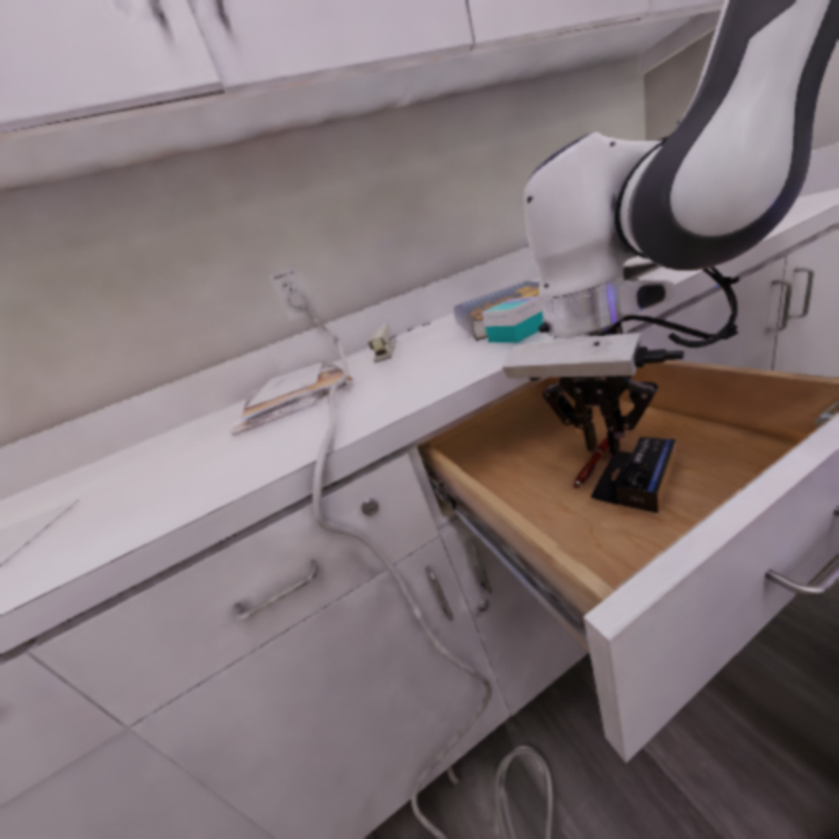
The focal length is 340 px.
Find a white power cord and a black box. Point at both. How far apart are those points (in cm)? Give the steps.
White power cord: at (323, 456), depth ≈ 40.3 cm
Black box: at (649, 469), depth ≈ 40.2 cm
Difference in the image plane ≈ 38.7 cm
Depth difference = 40.3 - 40.2 = 0.1 cm
Total distance = sqrt(difference in the image plane^2 + depth difference^2) = sqrt(38.7^2 + 0.1^2) = 38.7 cm
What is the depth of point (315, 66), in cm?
53.0
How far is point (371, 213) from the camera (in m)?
0.916
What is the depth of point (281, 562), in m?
0.433
